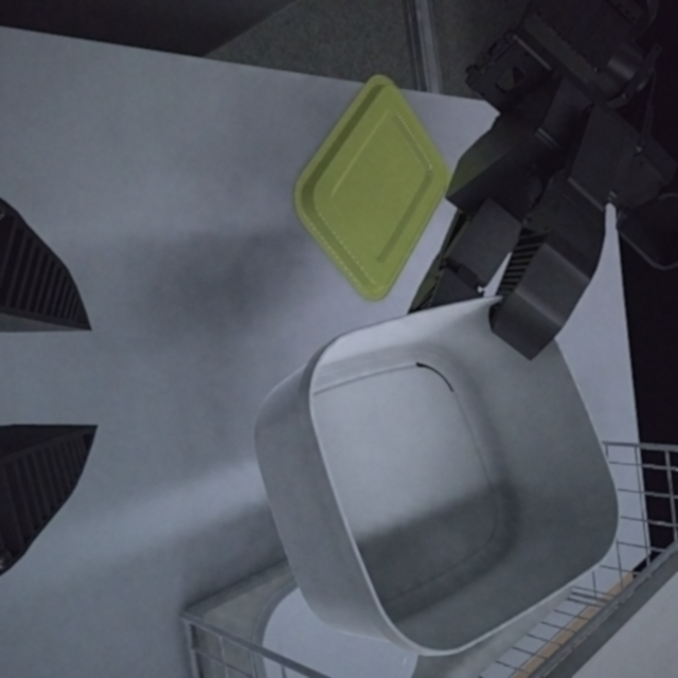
Operator: Operator question: how far should I jog the arm left/right and up/down to center on the white food container at (409, 464)? Use a full sentence.
Robot: Move 89 millimeters right and 42 millimeters down to align with the white food container at (409, 464).
Operator: How far is pixel (430, 479) displaced vertically from the end effector's aim, in the end effector frame? Tell me briefly.
Robot: Target offset 49 millimeters down.
Operator: would 200 millimeters of forward travel leave the gripper short of the white food container at (409, 464)
True or false?
Robot: False.
Operator: To get the tool pointing straight at pixel (489, 76), which way do I go and by how much? Tell me briefly.
Robot: About 132 millimeters right and 160 millimeters up.
Operator: vertical distance from gripper axis to pixel (157, 49) (gripper frame)? Tell me briefly.
Robot: 205 millimeters up.
